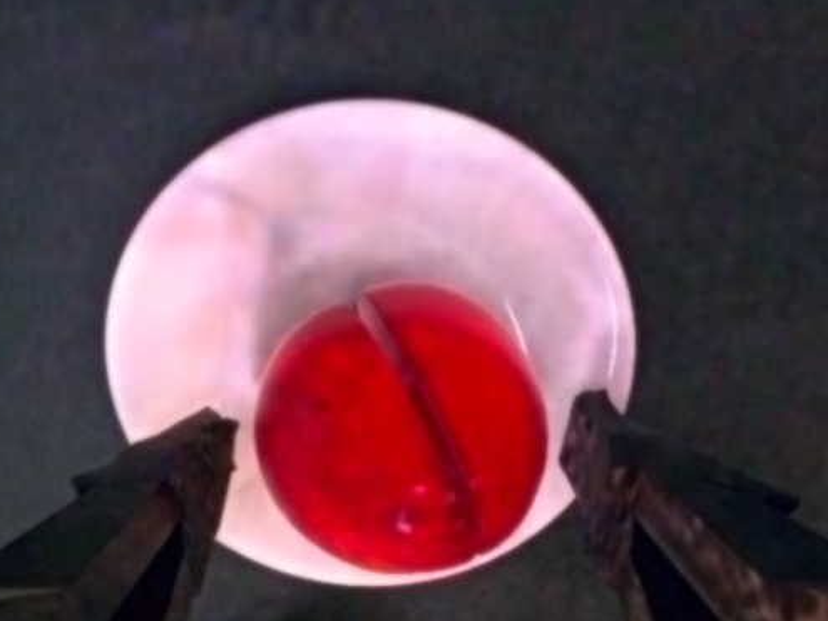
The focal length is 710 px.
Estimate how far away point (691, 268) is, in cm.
13.8
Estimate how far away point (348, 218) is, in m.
0.13
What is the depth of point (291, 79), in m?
0.12
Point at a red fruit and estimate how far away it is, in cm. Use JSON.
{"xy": [388, 509], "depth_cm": 9.7}
